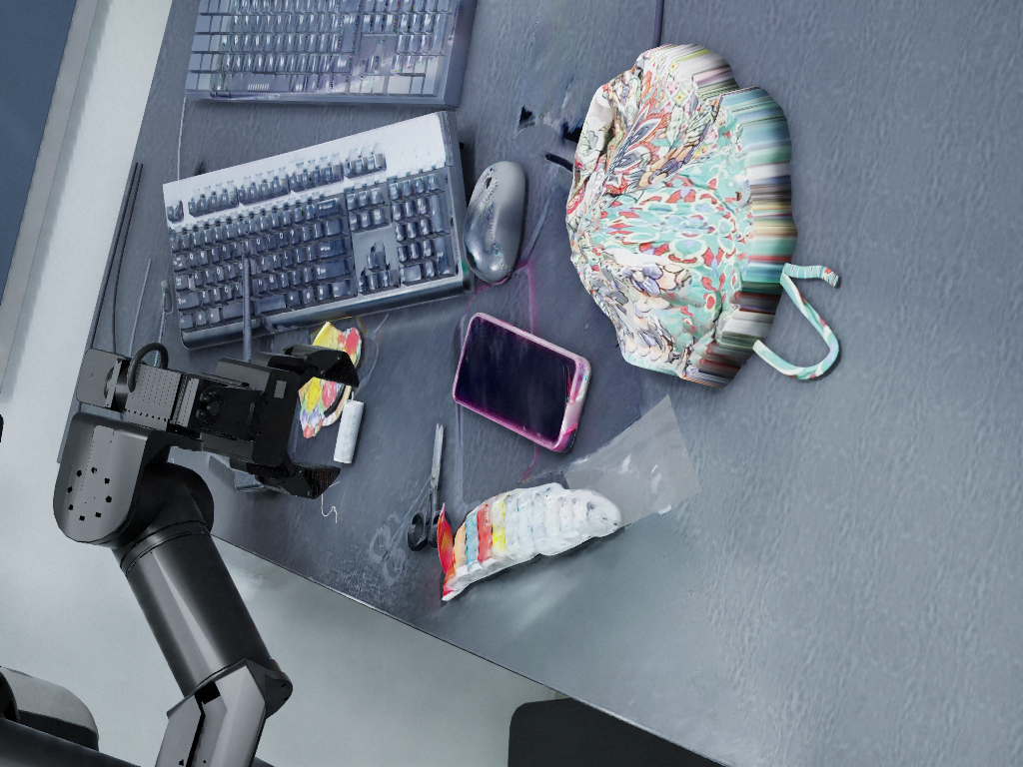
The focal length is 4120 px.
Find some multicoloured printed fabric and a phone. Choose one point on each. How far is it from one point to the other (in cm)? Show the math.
Multicoloured printed fabric: pixel (702, 176), depth ~ 331.7 cm
Phone: pixel (530, 372), depth ~ 352.4 cm
Offset in the image plane ~ 20.9 cm
Depth offset = 352.4 - 331.7 = 20.7 cm
Total distance = sqrt(offset in the image plane**2 + depth offset**2) = sqrt(20.9**2 + 20.7**2) = 29.4 cm
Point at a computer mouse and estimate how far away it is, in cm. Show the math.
Pixel: (489, 237)
Edges: (485, 280), (502, 161)
Span in pixels = sqrt((502 - 485)**2 + (280 - 161)**2) = 120 px
Real span ~ 10.5 cm
Distance from the camera = focal length * real span / span in pixels = 4120 * 10.5 / 120 = 360.5 cm
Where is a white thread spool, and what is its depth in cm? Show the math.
Pixel: (348, 425)
Edges: (341, 462), (354, 401)
Span in pixels = sqrt((354 - 341)**2 + (462 - 401)**2) = 62 px
Real span ~ 5.6 cm
Distance from the camera = focal length * real span / span in pixels = 4120 * 5.6 / 62 = 372.1 cm
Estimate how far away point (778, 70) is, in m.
3.344
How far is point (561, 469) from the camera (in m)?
3.490
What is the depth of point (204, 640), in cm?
319.6
